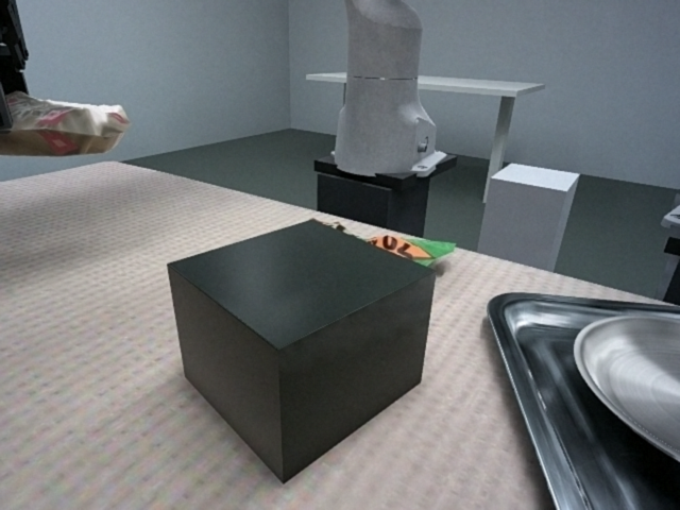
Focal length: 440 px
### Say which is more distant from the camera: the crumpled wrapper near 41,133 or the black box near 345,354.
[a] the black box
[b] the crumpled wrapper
b

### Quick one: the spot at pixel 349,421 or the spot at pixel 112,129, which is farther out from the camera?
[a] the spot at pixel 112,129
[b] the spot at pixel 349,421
a

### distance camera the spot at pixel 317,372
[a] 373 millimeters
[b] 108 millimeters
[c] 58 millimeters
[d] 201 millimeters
d

